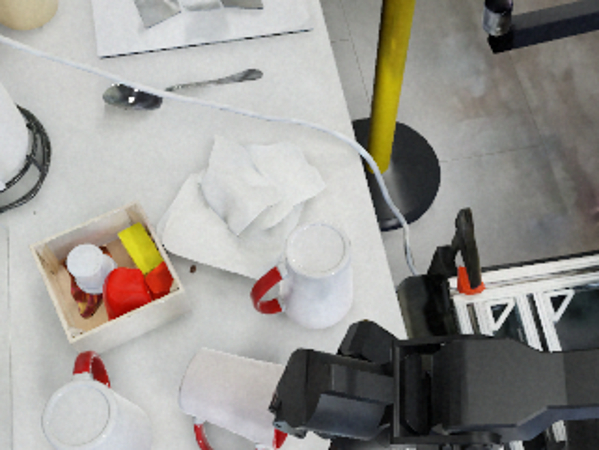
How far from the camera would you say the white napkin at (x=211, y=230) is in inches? 34.3
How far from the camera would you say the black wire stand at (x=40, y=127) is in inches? 37.1
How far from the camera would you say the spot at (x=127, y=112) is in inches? 38.5
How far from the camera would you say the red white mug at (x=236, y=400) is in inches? 28.1
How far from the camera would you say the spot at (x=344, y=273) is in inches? 29.7
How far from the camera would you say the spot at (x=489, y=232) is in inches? 72.9
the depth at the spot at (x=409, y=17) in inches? 54.3
